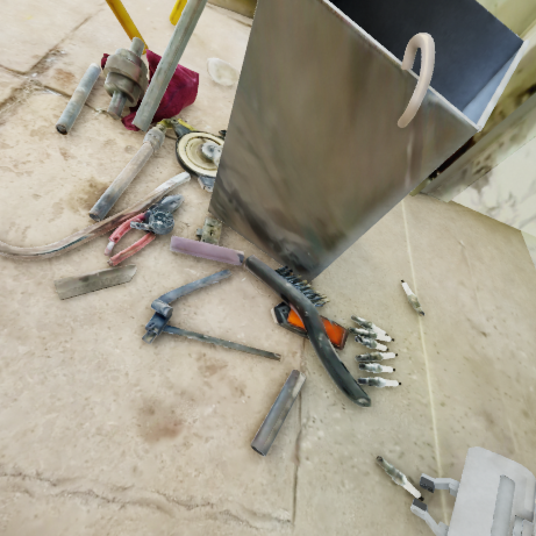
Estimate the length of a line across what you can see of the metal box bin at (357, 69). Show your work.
Real span ≈ 22.7 cm
Opposite edges: (251, 27), (427, 175)
Span in the image = √((427 - 251)² + (175 - 27)²) = 230 px
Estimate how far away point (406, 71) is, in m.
0.238
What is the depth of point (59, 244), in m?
0.423
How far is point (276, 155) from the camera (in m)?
0.372
